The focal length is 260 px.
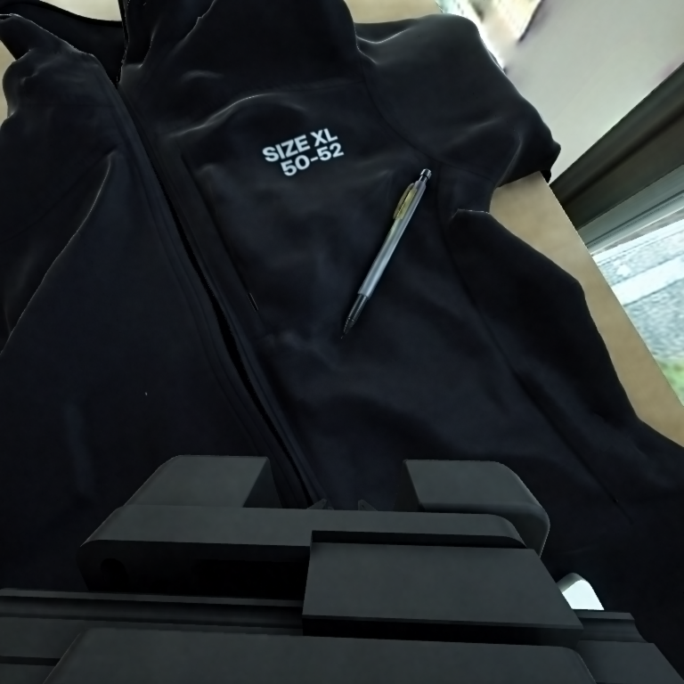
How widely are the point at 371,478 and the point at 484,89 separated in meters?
0.319

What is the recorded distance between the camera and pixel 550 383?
17.0 centimetres

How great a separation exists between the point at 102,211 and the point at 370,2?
334 mm

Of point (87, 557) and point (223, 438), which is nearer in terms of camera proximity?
point (87, 557)

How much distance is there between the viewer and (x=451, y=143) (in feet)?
0.665

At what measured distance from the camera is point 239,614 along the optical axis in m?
0.032

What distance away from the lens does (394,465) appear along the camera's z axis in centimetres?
17.3

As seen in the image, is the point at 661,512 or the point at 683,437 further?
the point at 683,437

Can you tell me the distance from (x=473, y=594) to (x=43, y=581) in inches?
9.43

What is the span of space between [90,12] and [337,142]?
11.40 inches

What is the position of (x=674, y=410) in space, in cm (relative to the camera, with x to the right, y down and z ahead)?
(26.6, 5.4, 20.5)

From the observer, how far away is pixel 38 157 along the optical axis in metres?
0.184

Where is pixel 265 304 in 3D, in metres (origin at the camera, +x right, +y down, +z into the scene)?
(-0.053, -0.026, 0.179)

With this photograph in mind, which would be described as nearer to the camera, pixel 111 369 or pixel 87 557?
pixel 87 557

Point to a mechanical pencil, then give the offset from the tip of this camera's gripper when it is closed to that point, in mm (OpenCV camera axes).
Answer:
[409,201], offset (49, -195, 50)

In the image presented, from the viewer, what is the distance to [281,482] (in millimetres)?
162

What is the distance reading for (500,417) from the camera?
16.9cm

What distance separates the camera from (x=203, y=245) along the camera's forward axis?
7.41 inches
